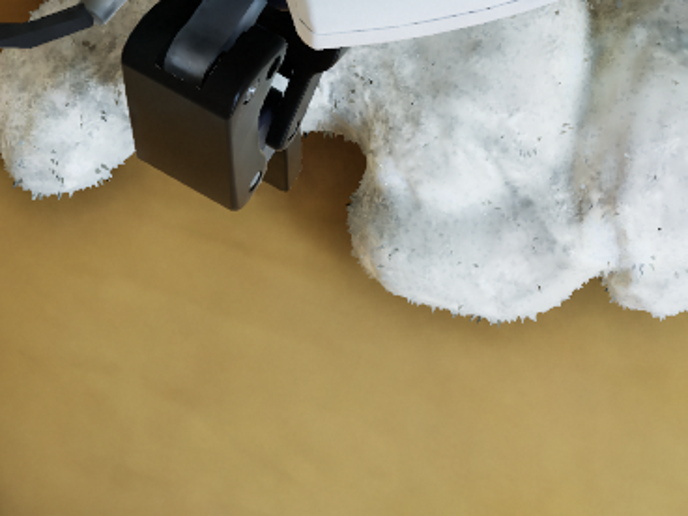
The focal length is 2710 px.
point <286, 208> distance from lens - 68.9cm
further back: the white plush toy at <546, 182> or point <311, 38> - the white plush toy at <546, 182>
3D dist the white plush toy at <546, 182> to point <610, 2> - 4.8cm
point <464, 6> vs point <662, 397> nearer - point <464, 6>
